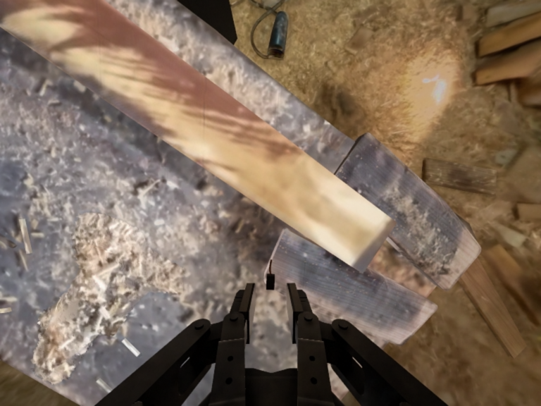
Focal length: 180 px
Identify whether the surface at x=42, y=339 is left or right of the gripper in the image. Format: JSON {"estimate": "left"}
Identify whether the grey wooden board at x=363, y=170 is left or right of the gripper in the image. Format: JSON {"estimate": "right"}
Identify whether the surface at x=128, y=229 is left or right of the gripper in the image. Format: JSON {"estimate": "left"}
